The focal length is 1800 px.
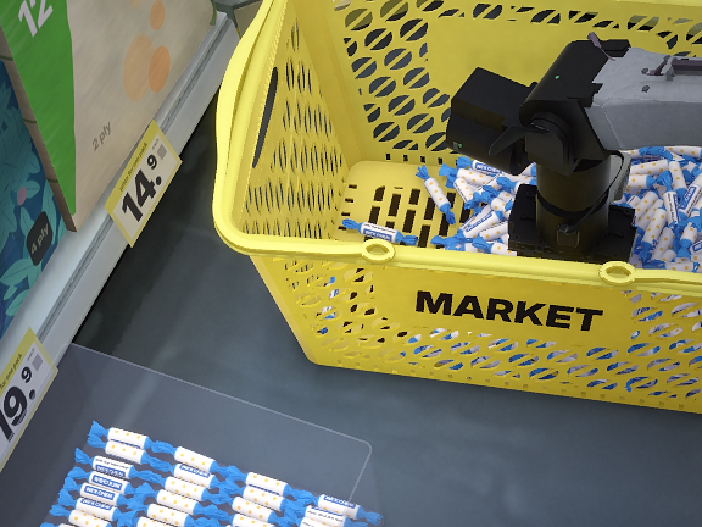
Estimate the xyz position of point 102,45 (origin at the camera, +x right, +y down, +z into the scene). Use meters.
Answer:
(-0.207, -0.182, 1.503)

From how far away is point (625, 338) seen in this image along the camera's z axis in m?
1.45

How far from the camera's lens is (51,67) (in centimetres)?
144.1

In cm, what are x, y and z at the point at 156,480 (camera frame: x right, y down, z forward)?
(-16.6, 18.4, 153.3)

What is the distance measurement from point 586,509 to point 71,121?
53.4 cm

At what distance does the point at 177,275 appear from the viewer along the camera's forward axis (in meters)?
1.68

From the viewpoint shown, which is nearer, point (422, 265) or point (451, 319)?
point (422, 265)

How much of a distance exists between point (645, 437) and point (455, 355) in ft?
0.57

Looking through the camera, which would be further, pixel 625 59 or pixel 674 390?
pixel 674 390

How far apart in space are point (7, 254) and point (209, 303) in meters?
0.24

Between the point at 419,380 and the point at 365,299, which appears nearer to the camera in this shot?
the point at 365,299

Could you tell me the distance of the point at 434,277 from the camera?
1420 mm

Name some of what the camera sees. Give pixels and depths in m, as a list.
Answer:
- yellow plastic basket (473,293): 1.431 m

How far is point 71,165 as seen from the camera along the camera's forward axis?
1.52 m

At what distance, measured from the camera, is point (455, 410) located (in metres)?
1.56

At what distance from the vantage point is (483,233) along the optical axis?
1632mm

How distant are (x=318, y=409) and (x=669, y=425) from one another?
300 mm

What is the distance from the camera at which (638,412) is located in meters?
1.54
